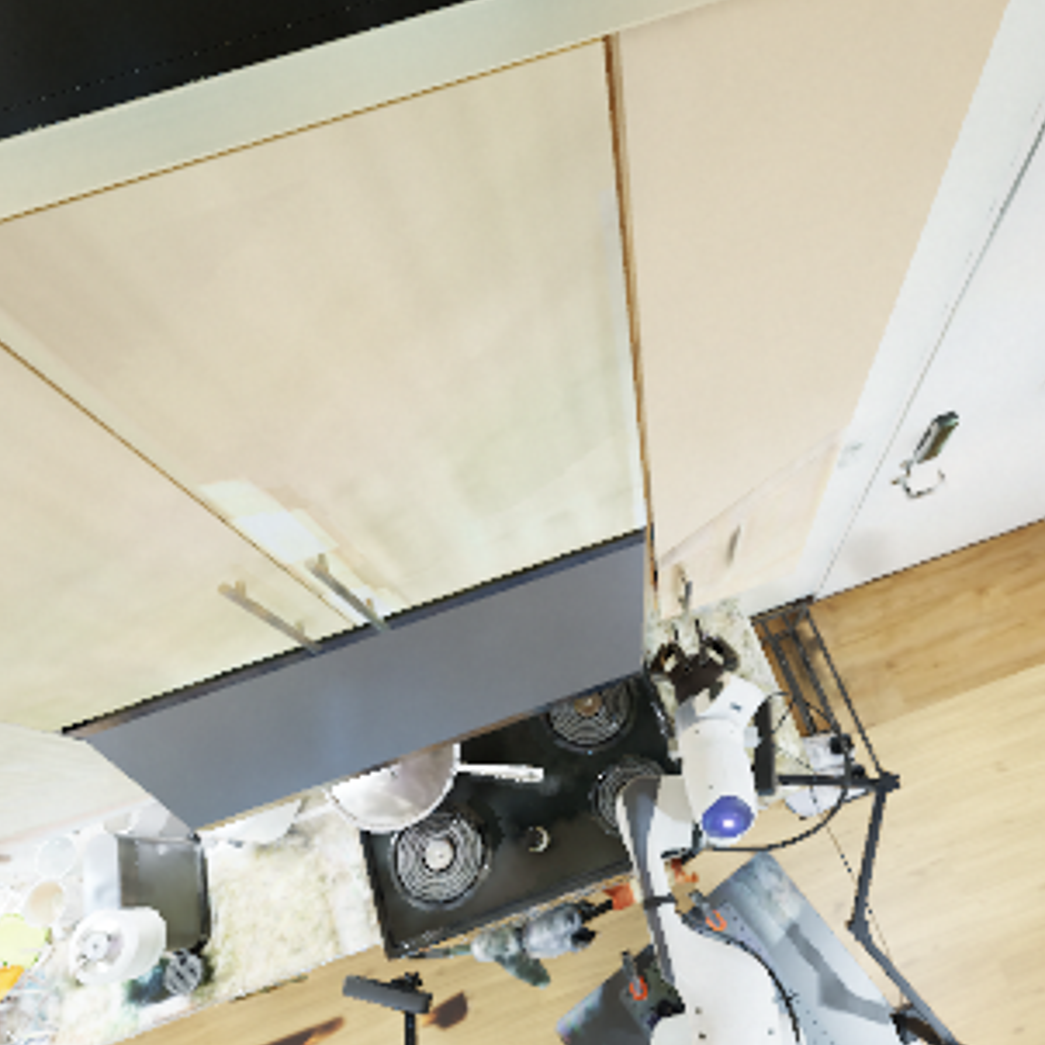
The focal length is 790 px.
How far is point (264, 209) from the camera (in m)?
0.443
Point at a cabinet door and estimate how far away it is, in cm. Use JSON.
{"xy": [749, 285], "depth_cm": 65.4}
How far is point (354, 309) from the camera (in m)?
0.529
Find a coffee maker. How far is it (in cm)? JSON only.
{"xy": [126, 936], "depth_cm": 151.9}
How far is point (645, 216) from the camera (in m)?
0.549
